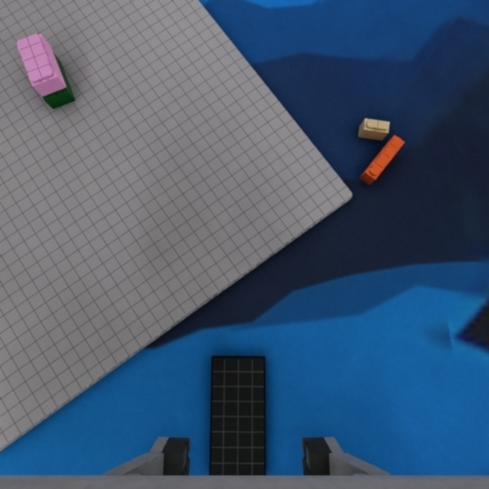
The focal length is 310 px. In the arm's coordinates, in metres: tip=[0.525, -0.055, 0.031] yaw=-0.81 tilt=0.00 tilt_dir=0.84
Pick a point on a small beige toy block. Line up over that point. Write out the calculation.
Small beige toy block: pixel (368, 130)
Spot straight below the gripper: (245, 426)
Gap right in the image ≈ 0.078 m
Gap up in the image ≈ 0.176 m
Image right, in the arm's axes = (cos(yaw), sin(yaw)) = (cos(-0.81), sin(-0.81)) = (0.689, -0.724)
Image up, in the arm's axes = (-sin(yaw), cos(yaw)) = (0.724, 0.689)
Move = gap right * image right + gap up * image up = 0.078 * (0.689, -0.724) + 0.176 * (0.724, 0.689) = (0.181, 0.065) m
Goal = tip + move = (0.525, -0.055) + (0.181, 0.065) = (0.706, 0.010) m
Distance to move = sqrt(0.181^2 + 0.065^2) = 0.192 m
Lined up before the move (within 0.02 m)? 0.192 >= 0.02, so no
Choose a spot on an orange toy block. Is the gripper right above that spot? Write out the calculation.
Orange toy block: pixel (396, 142)
Spot straight below the gripper: (245, 426)
Gap right in the image ≈ 0.093 m
Gap up in the image ≈ 0.167 m
Image right, in the arm's axes = (cos(yaw), sin(yaw)) = (cos(-0.81), sin(-0.81)) = (0.689, -0.724)
Image up, in the arm's axes = (-sin(yaw), cos(yaw)) = (0.724, 0.689)
Move = gap right * image right + gap up * image up = 0.093 * (0.689, -0.724) + 0.167 * (0.724, 0.689) = (0.185, 0.048) m
Goal = tip + move = (0.525, -0.055) + (0.185, 0.048) = (0.710, -0.007) m
Distance to move = sqrt(0.185^2 + 0.048^2) = 0.191 m
Lined up (within 0.02 m)? 0.191 >= 0.02, so no
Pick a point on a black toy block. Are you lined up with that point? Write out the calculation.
Black toy block: pixel (242, 382)
Spot straight below the gripper: (245, 426)
Gap right in the image ≈ -0.002 m
Gap up in the image ≈ 0.024 m
Image right, in the arm's axes = (cos(yaw), sin(yaw)) = (cos(-0.81), sin(-0.81)) = (0.689, -0.724)
Image up, in the arm's axes = (-sin(yaw), cos(yaw)) = (0.724, 0.689)
Move = gap right * image right + gap up * image up = -0.002 * (0.689, -0.724) + 0.024 * (0.724, 0.689) = (0.016, 0.018) m
Goal = tip + move = (0.525, -0.055) + (0.016, 0.018) = (0.541, -0.037) m
Distance to move = sqrt(0.016^2 + 0.018^2) = 0.024 m
Lined up (within 0.02 m)? 0.024 >= 0.02, so no
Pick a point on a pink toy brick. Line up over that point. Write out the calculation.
Pink toy brick: pixel (36, 48)
Spot straight below the gripper: (245, 426)
Gap right in the image ≈ -0.125 m
Gap up in the image ≈ 0.218 m
Image right, in the arm's axes = (cos(yaw), sin(yaw)) = (cos(-0.81), sin(-0.81)) = (0.689, -0.724)
Image up, in the arm's axes = (-sin(yaw), cos(yaw)) = (0.724, 0.689)
Move = gap right * image right + gap up * image up = -0.125 * (0.689, -0.724) + 0.218 * (0.724, 0.689) = (0.072, 0.241) m
Goal = tip + move = (0.525, -0.055) + (0.072, 0.241) = (0.597, 0.186) m
Distance to move = sqrt(0.072^2 + 0.241^2) = 0.252 m
Lined up before the move (within 0.02 m)? 0.252 >= 0.02, so no
